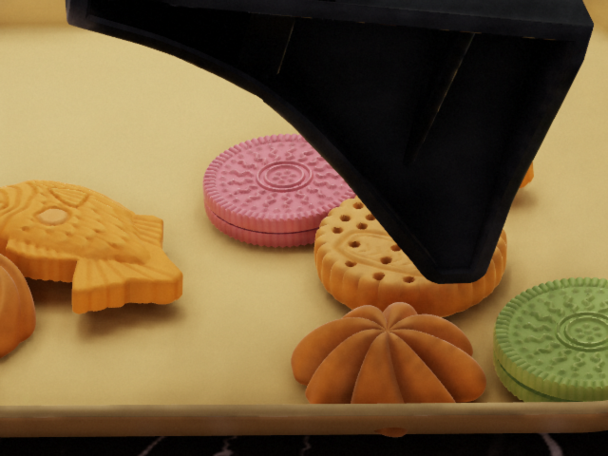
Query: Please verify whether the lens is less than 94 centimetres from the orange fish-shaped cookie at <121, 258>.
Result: Yes
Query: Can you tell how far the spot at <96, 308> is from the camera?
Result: 52.5 centimetres
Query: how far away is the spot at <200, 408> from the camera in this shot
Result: 47.9 centimetres
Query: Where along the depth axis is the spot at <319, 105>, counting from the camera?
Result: 42.9 centimetres
